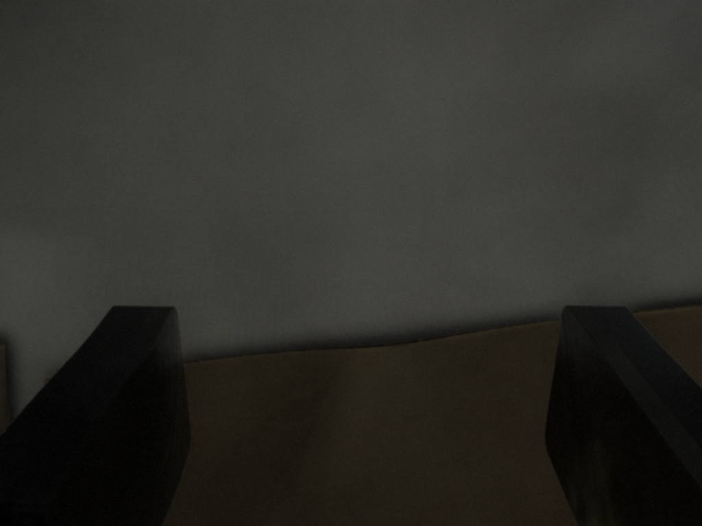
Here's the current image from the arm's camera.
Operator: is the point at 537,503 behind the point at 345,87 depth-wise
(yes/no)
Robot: yes
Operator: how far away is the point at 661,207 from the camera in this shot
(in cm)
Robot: In this image, the depth of the point at 661,207 is roughly 13.9 centimeters.
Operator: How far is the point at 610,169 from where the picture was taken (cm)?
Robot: Along the camera's viewing axis, the point at 610,169 is 13.7 centimeters out.
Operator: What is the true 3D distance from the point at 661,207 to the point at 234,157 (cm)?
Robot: The direct distance between the point at 661,207 and the point at 234,157 works out to 9.3 centimeters.
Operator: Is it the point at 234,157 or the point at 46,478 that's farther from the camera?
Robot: Ranking the point at 234,157 and the point at 46,478 by depth, the farther comes out as the point at 234,157.
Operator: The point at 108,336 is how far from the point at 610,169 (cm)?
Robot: Measured in 3D, the distance from the point at 610,169 to the point at 108,336 is 10.9 centimeters.
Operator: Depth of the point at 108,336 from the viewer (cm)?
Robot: Seen from the camera, the point at 108,336 lies at a depth of 7.0 centimeters.
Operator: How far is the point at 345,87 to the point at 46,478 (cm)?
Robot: Measured in 3D, the distance from the point at 345,87 to the point at 46,478 is 10.1 centimeters.
